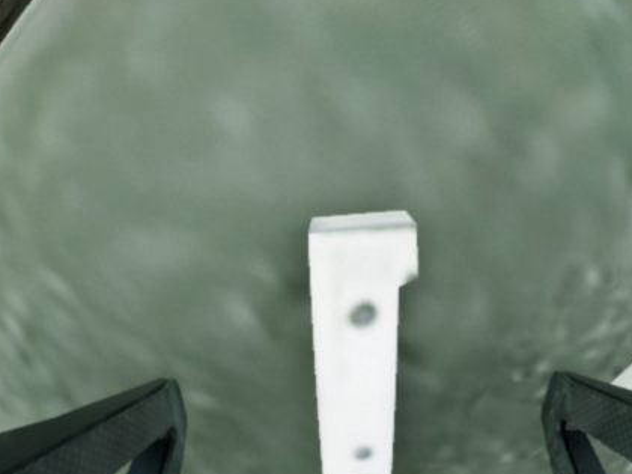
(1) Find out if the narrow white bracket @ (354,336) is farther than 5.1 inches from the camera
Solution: no
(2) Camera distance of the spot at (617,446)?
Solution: It's roughly 1.9 inches from the lens.
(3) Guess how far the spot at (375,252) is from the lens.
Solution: The camera is 2.9 inches from the spot at (375,252).
